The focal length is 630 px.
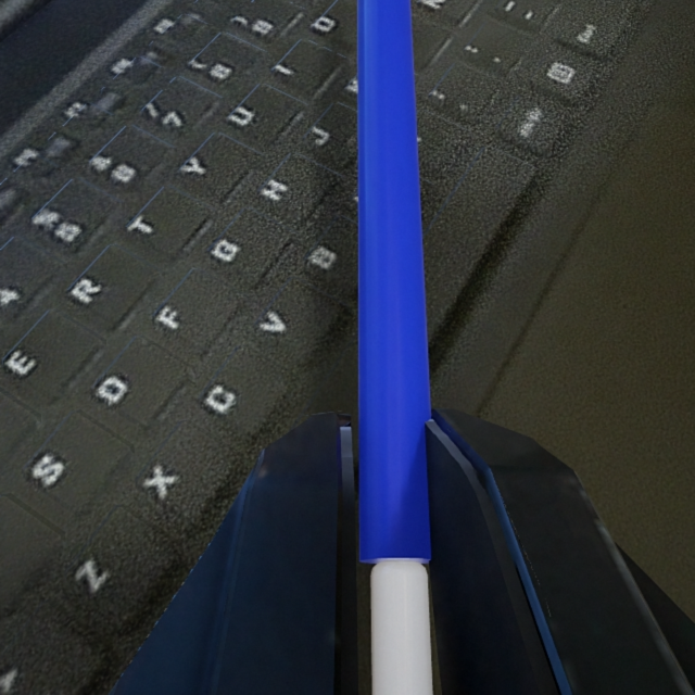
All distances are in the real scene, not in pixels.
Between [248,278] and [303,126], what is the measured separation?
0.042m

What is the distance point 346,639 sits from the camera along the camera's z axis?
0.125ft

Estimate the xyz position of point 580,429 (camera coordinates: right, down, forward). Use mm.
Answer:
(43, 15, 117)

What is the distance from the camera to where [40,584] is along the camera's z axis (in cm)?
10.4

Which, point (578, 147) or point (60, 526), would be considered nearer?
point (60, 526)

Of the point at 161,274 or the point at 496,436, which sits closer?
the point at 496,436

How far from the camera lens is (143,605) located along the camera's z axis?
0.336ft

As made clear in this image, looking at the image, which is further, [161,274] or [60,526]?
[161,274]

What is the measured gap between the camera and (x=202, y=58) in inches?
6.02

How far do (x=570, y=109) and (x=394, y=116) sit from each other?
0.078 meters

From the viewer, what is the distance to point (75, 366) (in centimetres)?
11.9

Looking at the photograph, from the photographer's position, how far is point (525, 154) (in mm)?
143

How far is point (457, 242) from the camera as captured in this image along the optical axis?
132 millimetres

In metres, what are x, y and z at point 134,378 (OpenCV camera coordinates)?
(-0.040, 0.006, 0.118)

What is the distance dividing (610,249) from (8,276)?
4.89 inches

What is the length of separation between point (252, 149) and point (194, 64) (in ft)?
0.098

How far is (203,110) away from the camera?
0.146 m

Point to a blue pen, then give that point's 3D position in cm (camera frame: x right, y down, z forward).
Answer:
(404, 518), at (0.6, 1.9, 6.9)
